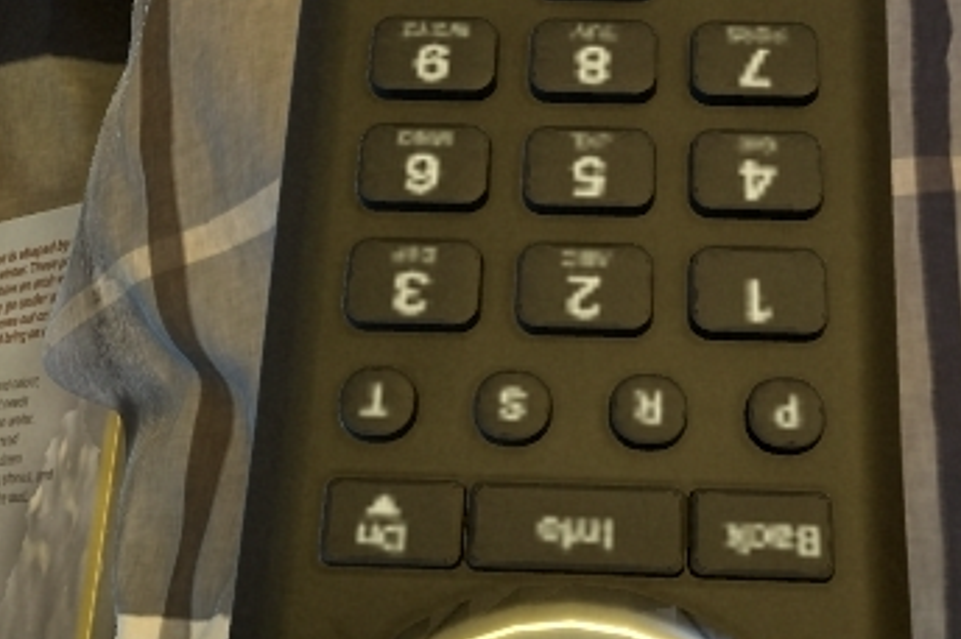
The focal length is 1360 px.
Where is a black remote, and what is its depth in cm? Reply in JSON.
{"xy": [540, 590], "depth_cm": 9.1}
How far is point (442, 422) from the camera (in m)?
0.10
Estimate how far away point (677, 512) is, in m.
0.09
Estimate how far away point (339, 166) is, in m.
0.10
